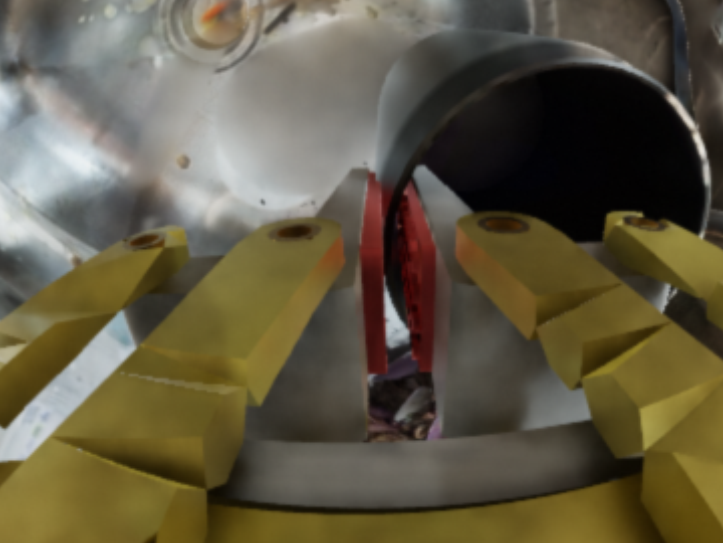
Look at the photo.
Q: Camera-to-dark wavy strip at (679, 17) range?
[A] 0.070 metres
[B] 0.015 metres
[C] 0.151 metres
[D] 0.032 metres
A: C
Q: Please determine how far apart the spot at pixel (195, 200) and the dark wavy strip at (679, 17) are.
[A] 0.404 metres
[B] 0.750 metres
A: A
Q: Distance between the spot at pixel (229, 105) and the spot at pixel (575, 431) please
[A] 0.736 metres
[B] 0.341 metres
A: B
